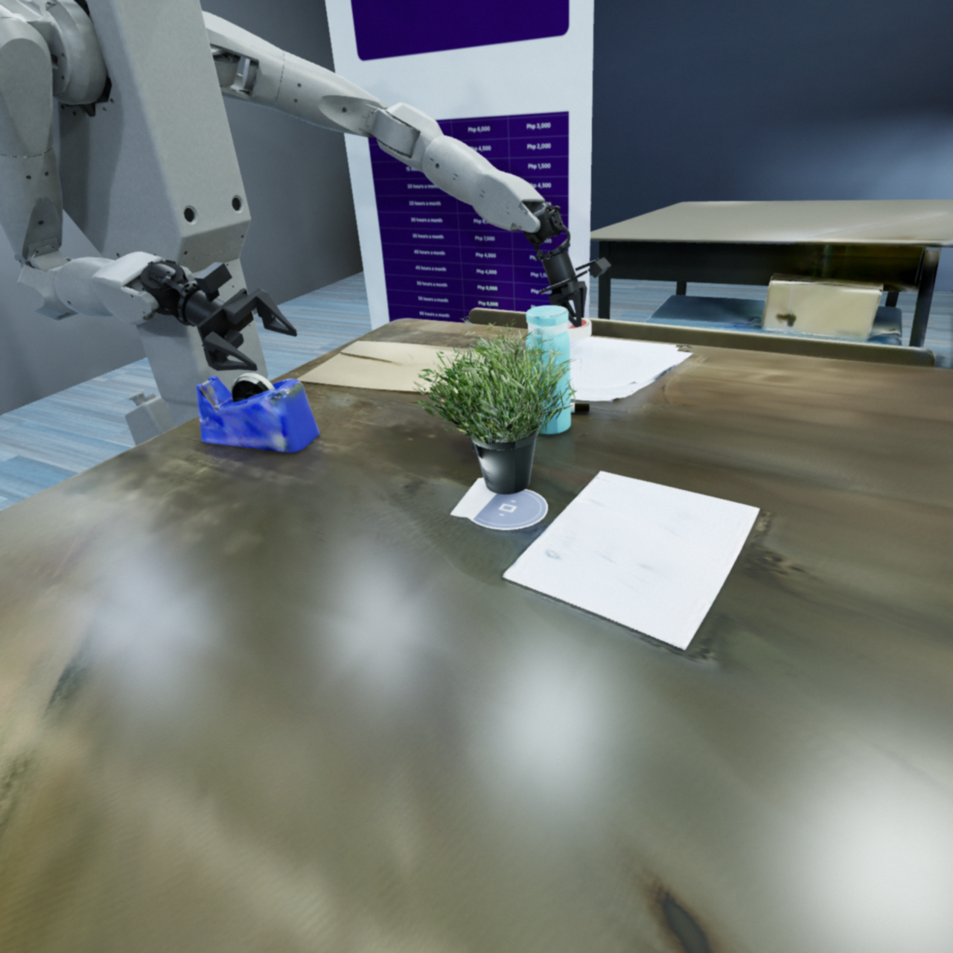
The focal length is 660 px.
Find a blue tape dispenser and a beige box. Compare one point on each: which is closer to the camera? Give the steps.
Blue tape dispenser: at (220, 417), depth ≈ 111.5 cm
Beige box: at (812, 311), depth ≈ 218.1 cm
Depths: 111.5 < 218.1
Closer: blue tape dispenser
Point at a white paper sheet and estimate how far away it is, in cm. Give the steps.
Location: (599, 548)
Opposite edges: (560, 514), (725, 580)
Span in the image = √((725 − 560)² + (580 − 514)²) = 178 px
Real span ≈ 22.3 cm
Distance from the camera = focal length × real span / span in the image = 660 × 22.3 / 178 = 82.7 cm
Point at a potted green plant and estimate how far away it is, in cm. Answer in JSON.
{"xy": [511, 446], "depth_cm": 87.1}
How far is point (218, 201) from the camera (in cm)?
124.4
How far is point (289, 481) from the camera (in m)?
1.014
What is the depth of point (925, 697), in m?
0.579
